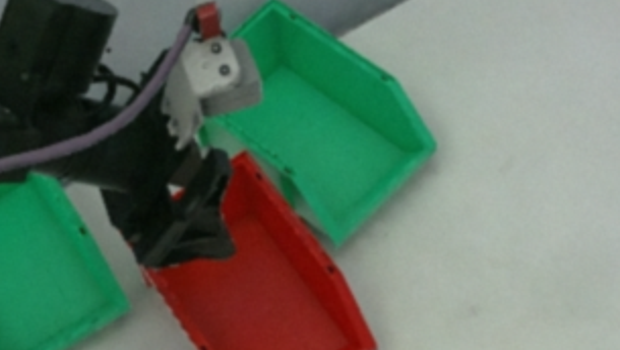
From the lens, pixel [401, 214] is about 1194mm away.
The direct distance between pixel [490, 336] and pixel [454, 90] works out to 235mm.
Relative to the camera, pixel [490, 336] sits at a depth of 1126mm.
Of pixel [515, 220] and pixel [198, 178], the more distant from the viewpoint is pixel [515, 220].
